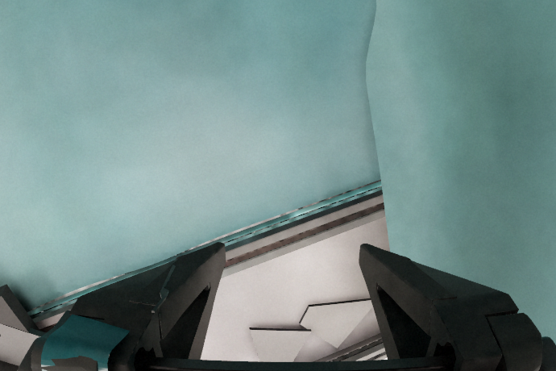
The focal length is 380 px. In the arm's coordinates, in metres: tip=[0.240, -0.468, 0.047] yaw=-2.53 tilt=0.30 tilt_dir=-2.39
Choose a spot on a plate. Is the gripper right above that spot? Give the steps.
Plate: at (282, 339)
Going straight down, the gripper lands at: (244, 171)
Gap right in the picture ≈ 0.023 m
Gap up in the picture ≈ -0.158 m
Picture right, in the arm's axes = (cos(yaw), sin(yaw)) = (cos(-2.53), sin(-2.53)) = (-0.819, -0.574)
Picture up, in the arm's axes = (-sin(yaw), cos(yaw)) = (0.574, -0.819)
Move = gap right · picture right + gap up · picture up = 0.023 · (-0.819, -0.574) + (-0.158) · (0.574, -0.819) = (-0.110, 0.116) m
New position = tip + move = (0.240, -0.468) + (-0.110, 0.116) = (0.130, -0.352) m
Length of the move = √((-0.110)² + 0.116²) = 0.160 m
Lined up (within 0.02 m)? 0.160 ≥ 0.02, so no
